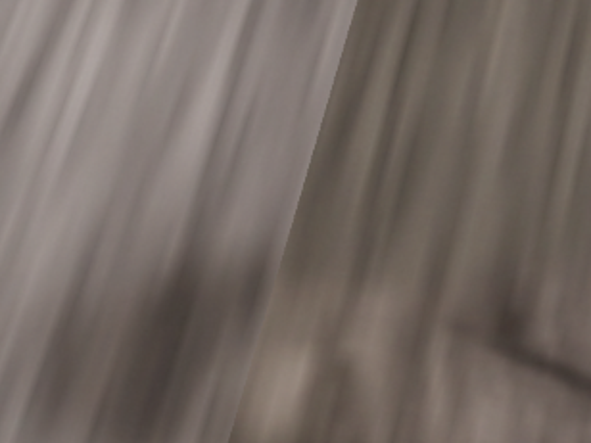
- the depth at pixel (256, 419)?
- 224 cm
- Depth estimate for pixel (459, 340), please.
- 228 cm
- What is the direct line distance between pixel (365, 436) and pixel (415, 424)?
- 4 cm
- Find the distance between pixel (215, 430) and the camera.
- 224 cm
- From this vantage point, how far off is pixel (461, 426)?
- 222 cm
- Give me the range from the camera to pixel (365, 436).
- 222 cm
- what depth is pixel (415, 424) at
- 222 cm
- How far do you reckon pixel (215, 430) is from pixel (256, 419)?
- 4 cm
